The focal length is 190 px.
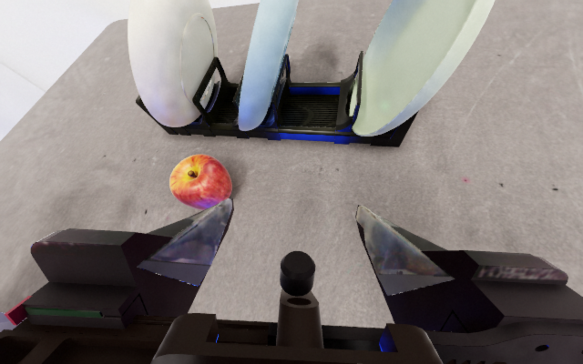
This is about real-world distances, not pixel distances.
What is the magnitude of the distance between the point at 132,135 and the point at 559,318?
1.718 feet

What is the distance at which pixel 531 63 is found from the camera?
1.023 feet

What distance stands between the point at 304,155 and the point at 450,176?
19.7cm

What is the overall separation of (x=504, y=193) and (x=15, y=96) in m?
1.763

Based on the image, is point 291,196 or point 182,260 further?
point 291,196

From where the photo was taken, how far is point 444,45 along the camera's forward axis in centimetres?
18.0

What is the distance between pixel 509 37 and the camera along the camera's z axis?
0.342 metres

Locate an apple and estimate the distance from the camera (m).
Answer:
(193, 188), 0.230 m

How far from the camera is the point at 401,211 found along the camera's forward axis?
245mm

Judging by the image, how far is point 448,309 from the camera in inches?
2.61

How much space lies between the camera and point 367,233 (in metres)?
0.118

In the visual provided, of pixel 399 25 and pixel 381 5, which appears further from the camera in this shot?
pixel 381 5

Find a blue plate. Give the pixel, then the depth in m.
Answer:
(264, 58), 0.177 m

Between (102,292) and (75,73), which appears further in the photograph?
(75,73)

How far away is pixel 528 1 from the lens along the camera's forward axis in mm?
375

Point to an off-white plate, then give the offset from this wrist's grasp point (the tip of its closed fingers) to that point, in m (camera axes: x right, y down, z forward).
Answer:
[181,29], offset (-0.127, -0.193, 0.081)

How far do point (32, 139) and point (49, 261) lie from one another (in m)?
0.628

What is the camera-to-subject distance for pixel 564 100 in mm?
276

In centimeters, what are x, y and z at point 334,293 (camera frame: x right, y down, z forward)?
(4.9, 12.5, 21.9)

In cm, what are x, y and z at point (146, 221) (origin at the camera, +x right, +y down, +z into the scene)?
(-22.1, 6.0, 29.5)
